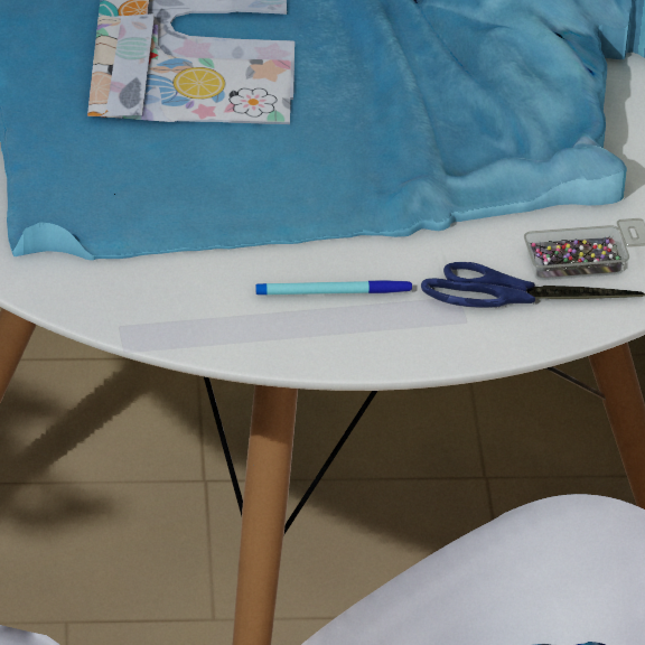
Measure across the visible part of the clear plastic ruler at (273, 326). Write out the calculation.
Real size ≈ 30.8 cm
Endpoints: (121, 339), (463, 310)
Apparent size = sqrt((463 - 121)^2 + (339 - 310)^2) = 343 px
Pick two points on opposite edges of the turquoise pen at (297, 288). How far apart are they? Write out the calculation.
Real size ≈ 10.1 cm
Endpoints: (255, 289), (368, 287)
Apparent size = sqrt((368 - 255)^2 + (289 - 287)^2) = 113 px
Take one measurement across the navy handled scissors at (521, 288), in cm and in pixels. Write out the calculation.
Real size ≈ 16.3 cm
Endpoints: (423, 279), (602, 297)
Apparent size = sqrt((602 - 423)^2 + (297 - 279)^2) = 180 px
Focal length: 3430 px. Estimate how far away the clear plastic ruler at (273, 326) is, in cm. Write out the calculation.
Distance from the camera = focal length * real size / apparent size = 3430 * 30.8 / 343 = 308.0 cm
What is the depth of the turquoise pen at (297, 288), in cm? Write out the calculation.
Distance from the camera = focal length * real size / apparent size = 3430 * 10.1 / 113 = 306.6 cm
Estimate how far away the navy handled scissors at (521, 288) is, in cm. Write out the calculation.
Distance from the camera = focal length * real size / apparent size = 3430 * 16.3 / 180 = 310.6 cm
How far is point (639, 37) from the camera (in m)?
3.395
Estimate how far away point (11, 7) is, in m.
3.397
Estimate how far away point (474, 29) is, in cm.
333.7
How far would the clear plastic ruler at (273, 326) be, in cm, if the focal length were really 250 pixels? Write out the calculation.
Distance from the camera = focal length * real size / apparent size = 250 * 30.8 / 343 = 22.4 cm
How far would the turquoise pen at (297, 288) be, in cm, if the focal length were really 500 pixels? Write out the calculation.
Distance from the camera = focal length * real size / apparent size = 500 * 10.1 / 113 = 44.7 cm
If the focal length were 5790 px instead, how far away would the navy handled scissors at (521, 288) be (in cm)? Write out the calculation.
Distance from the camera = focal length * real size / apparent size = 5790 * 16.3 / 180 = 524.3 cm
